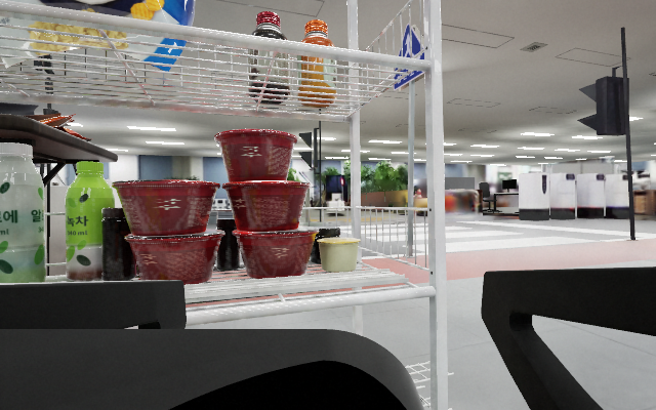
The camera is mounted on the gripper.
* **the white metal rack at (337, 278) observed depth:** 415 mm
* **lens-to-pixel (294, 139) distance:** 453 mm
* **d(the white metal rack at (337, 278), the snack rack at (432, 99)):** 244 mm
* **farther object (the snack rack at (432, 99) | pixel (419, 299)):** Pixel (419, 299)
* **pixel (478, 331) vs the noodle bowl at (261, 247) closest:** The noodle bowl at (261, 247)
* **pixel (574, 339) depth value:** 1112 mm
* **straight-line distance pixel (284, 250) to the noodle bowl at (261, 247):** 30 mm
